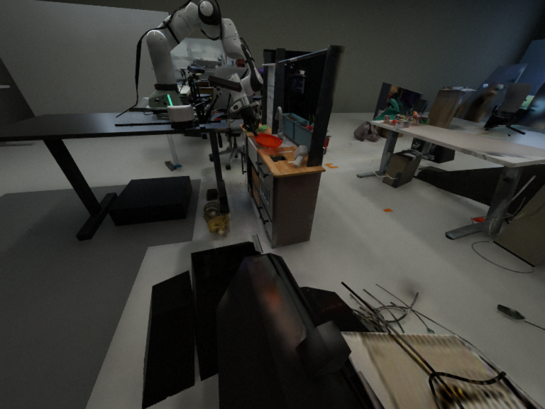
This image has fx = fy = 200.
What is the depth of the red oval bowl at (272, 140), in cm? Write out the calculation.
Real span ≈ 18.2 cm
Opposite edges: (254, 138), (281, 143)
Span in the image = √((281 - 254)² + (143 - 138)²) = 27 px
Depth = focal length · real span / span in the image = 200 · 18.2 / 27 = 134.8 cm
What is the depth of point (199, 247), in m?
1.33
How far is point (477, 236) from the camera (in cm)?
150.9
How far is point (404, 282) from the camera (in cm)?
115.1
